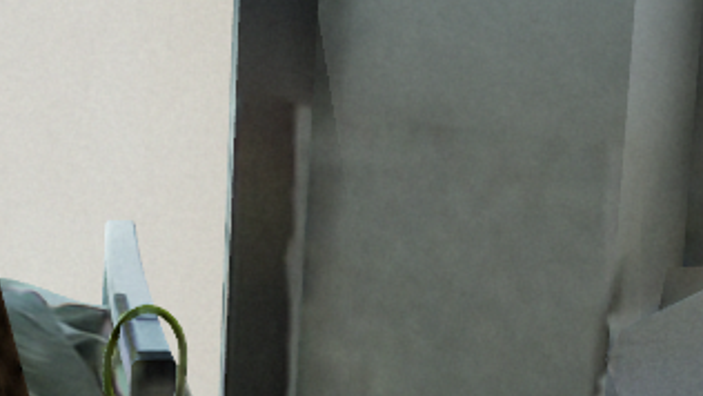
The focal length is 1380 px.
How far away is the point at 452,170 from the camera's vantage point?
1.239 m

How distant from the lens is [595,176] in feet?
3.763

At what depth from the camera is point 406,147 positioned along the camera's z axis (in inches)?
50.08

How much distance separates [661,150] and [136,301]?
473 mm

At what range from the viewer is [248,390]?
1361mm

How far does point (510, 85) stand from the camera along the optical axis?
3.924 feet

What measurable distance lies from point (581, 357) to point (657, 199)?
14.9 cm

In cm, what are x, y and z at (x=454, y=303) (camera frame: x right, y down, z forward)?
(9.3, 9.5, 124.4)

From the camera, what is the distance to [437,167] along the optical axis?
125.0 centimetres

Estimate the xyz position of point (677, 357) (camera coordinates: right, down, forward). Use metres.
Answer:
(0.263, 0.128, 1.118)

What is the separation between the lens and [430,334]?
1264mm

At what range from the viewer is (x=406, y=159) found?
1.273 metres

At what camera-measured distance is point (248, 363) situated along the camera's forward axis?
1.357 m

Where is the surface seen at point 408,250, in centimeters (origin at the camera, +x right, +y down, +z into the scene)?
(5.2, 4.8, 127.6)

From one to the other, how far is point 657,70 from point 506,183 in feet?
0.524
